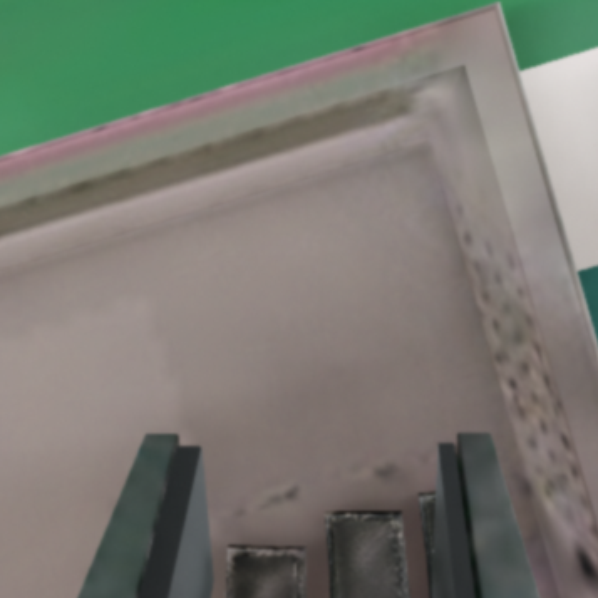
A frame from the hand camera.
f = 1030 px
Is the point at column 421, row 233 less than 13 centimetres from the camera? no
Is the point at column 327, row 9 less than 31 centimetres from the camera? yes
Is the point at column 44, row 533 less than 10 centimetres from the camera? no
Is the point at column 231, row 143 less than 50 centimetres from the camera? yes
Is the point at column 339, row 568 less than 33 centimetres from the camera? yes
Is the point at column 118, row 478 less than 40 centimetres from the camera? yes
